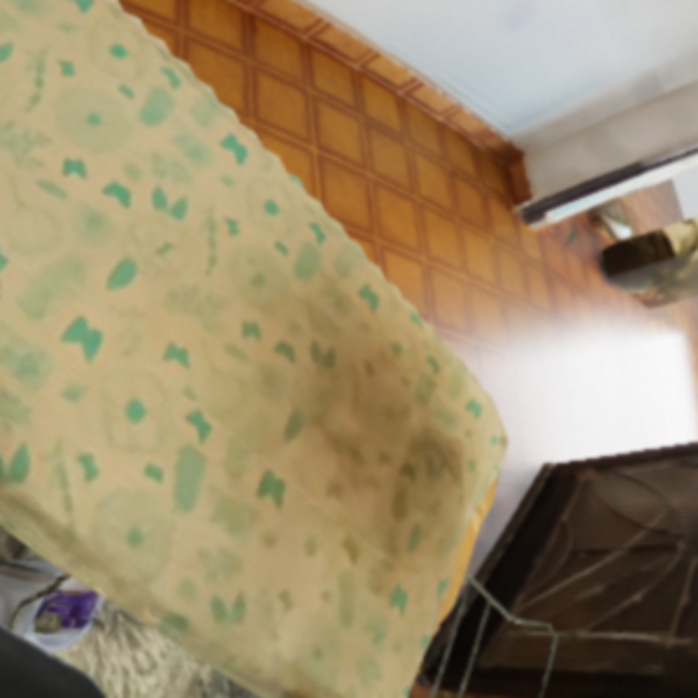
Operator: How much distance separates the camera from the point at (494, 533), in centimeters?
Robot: 185.5 cm
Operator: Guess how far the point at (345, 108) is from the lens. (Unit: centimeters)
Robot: 186.0 cm
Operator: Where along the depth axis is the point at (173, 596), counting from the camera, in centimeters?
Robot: 26.7 cm
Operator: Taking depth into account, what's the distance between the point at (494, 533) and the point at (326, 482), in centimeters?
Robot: 163.1 cm
